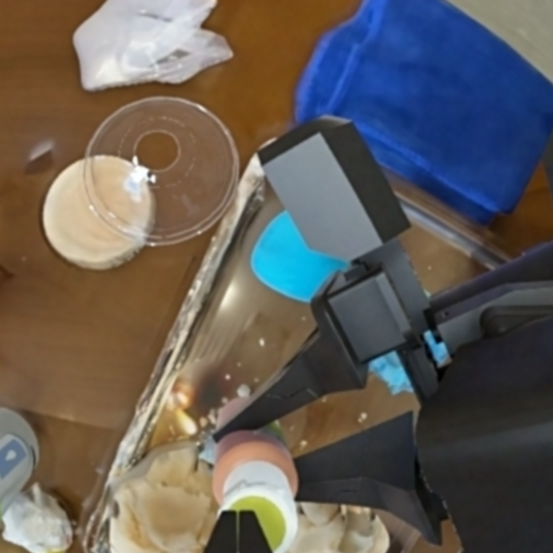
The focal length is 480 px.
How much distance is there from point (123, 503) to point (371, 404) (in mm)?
160

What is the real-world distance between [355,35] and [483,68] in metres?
0.089

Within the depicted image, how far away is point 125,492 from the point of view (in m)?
0.244

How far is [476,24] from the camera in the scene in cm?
29.0

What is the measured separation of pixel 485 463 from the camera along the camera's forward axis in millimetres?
78

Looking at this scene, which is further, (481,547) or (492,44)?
(492,44)

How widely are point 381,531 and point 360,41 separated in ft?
0.999

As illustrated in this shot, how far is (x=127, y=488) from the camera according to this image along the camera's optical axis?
0.812 feet

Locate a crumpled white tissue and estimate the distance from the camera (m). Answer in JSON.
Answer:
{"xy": [44, 519], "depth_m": 0.248}

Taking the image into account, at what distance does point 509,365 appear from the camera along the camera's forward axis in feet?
0.294

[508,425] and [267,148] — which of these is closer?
[508,425]

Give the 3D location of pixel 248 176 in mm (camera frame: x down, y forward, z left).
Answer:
(-57, 273, 15)

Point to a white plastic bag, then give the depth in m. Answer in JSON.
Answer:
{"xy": [164, 44], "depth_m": 0.271}

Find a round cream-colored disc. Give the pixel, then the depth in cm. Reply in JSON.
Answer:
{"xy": [87, 244], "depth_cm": 27.4}

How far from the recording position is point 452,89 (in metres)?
0.288

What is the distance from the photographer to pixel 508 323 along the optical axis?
0.108 meters

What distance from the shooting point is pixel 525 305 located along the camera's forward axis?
11.6cm

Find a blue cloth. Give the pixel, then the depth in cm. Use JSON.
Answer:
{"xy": [443, 109], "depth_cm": 28.7}

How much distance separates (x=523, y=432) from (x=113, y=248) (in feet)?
0.816

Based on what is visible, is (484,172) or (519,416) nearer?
(519,416)

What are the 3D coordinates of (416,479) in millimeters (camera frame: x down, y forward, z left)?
(64, 143, -47)
